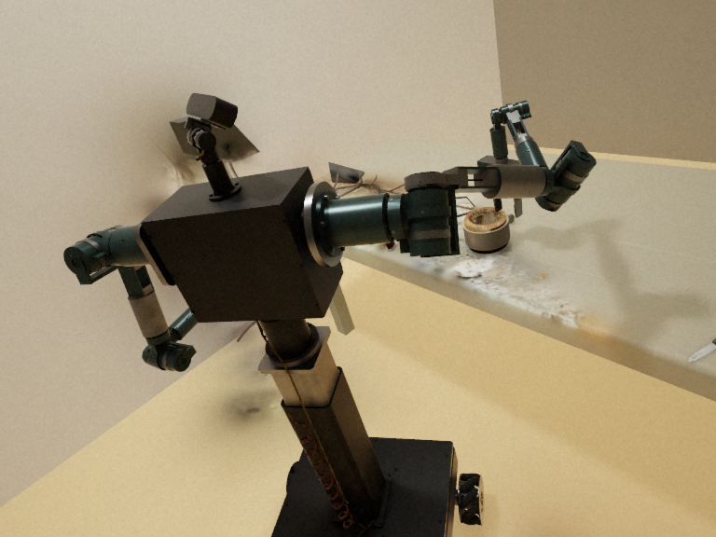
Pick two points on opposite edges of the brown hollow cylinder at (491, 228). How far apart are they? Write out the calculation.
Actual span ~ 13.8 cm
Opposite edges: (464, 232), (509, 227)
Span in the image = sqrt((509 - 464)**2 + (232 - 227)**2) = 45 px
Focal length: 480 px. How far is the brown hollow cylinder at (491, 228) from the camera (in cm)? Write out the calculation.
Depth = focal length * actual span / span in the image = 480 * 13.8 / 45 = 147.2 cm
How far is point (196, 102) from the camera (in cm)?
88.7
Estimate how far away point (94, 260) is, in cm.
105.7
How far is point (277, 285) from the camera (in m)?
0.951
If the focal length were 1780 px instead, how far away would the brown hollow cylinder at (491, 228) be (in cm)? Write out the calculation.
Depth = focal length * actual span / span in the image = 1780 * 13.8 / 45 = 545.9 cm
